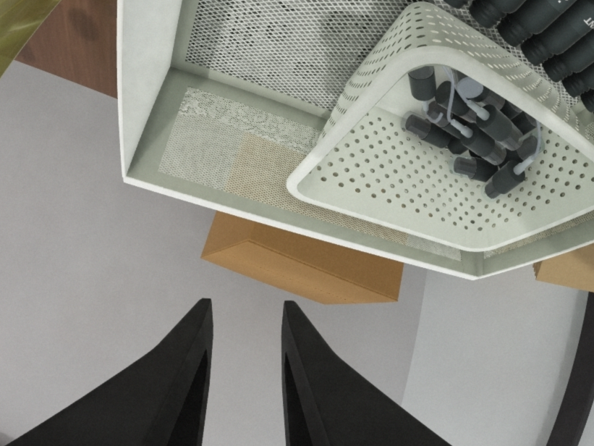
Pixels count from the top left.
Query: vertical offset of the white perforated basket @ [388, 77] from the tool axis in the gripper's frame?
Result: up by 0.058 m
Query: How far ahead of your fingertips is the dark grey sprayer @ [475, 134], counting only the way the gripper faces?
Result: ~0.167 m
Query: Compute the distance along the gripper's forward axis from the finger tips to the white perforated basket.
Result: ~0.080 m
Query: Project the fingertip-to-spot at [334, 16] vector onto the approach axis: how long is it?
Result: ~0.183 m
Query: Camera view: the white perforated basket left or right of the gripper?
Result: right
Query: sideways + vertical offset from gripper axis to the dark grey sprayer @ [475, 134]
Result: right by 0.167 m, up by 0.010 m
